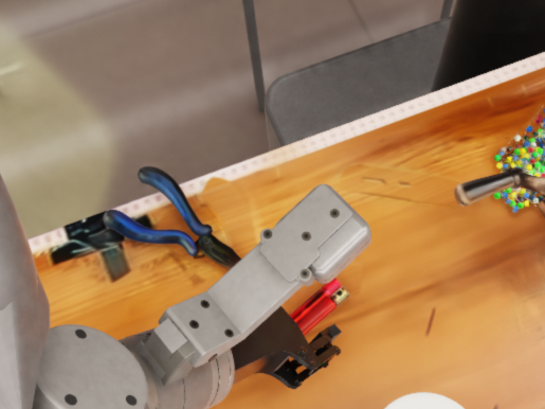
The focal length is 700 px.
Could you estimate how far the blue handled pliers seen at (169, 184) is from the camera? Reply in plain English. -> Approximately 62 centimeters.
Camera-to-surface at (476, 0) range? Reply in plain English. -> Roughly 74 centimeters.
Now find how far the surface at (393, 408) is from the blue handled pliers seen at (169, 184). Reply in plain English. -> Looks like 30 centimeters.
What's the camera depth reading for the surface at (340, 258)? Reply in plain English. -> Approximately 38 centimeters.
Estimate how far the surface at (295, 361) lies from the surface at (382, 86) in the physical scene. Reply in plain English. -> Roughly 83 centimeters in a straight line.
Give me the difference in range between the surface at (295, 361) and the surface at (82, 384), the first being farther. Reply in plain English. -> Around 19 centimeters deeper.
